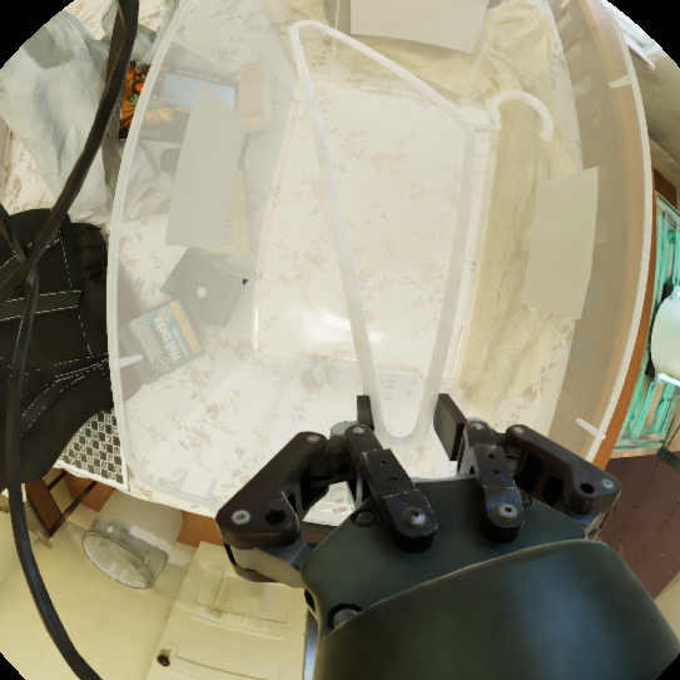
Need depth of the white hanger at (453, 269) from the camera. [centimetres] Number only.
16.5

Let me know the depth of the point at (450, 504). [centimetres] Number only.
8.0

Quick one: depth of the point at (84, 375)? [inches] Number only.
14.5

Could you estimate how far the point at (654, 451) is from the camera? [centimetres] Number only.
44.1

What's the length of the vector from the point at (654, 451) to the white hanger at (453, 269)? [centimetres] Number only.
82.4

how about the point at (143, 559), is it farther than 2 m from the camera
No

